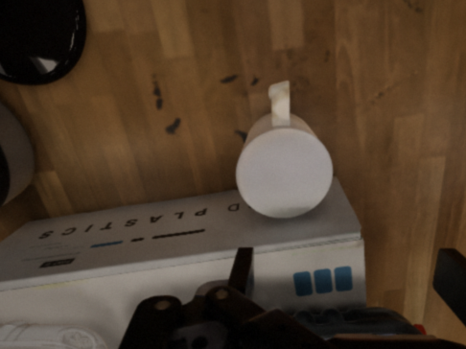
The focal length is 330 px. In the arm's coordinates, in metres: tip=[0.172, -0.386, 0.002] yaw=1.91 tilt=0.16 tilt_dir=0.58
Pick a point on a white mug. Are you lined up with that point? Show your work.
White mug: pixel (295, 165)
Going straight down, the gripper lands at: (314, 184)
Gap right in the image ≈ -0.015 m
Gap up in the image ≈ 0.016 m
Image right, in the arm's axes = (cos(yaw), sin(yaw)) = (cos(1.91), sin(1.91)) = (-0.333, 0.943)
Image up, in the arm's axes = (-sin(yaw), cos(yaw)) = (-0.943, -0.333)
Move = gap right × image right + gap up × image up = -0.015 × (-0.333, 0.943) + 0.016 × (-0.943, -0.333) = (-0.010, -0.019) m
New position = tip + move = (0.172, -0.386) + (-0.010, -0.019) = (0.162, -0.405) m
Length of the move = √((-0.010)² + (-0.019)²) = 0.021 m
Lined up (within 0.02 m)? 0.021 ≥ 0.02, so no
